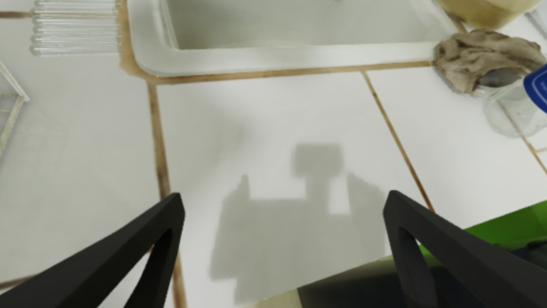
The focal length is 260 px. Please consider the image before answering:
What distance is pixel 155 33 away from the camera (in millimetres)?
281

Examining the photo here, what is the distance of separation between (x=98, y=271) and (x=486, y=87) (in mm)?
436

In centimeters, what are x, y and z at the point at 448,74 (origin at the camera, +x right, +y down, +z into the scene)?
(23.7, -10.8, 35.7)

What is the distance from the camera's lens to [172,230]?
0.346 ft

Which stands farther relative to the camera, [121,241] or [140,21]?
[140,21]

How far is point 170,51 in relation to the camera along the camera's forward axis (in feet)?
0.91

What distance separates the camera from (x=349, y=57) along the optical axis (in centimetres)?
33.8

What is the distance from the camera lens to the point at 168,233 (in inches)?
4.14

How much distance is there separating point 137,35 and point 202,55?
0.225 feet

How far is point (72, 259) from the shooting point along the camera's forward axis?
2.63 inches

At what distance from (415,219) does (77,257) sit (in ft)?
0.33

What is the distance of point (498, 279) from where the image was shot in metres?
0.06

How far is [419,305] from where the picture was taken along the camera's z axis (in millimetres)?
89

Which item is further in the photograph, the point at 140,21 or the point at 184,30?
the point at 184,30

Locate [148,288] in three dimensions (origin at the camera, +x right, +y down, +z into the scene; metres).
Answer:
(-0.045, 0.048, 0.095)

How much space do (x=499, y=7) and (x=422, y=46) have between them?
138 millimetres

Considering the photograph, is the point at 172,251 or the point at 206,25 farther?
the point at 206,25
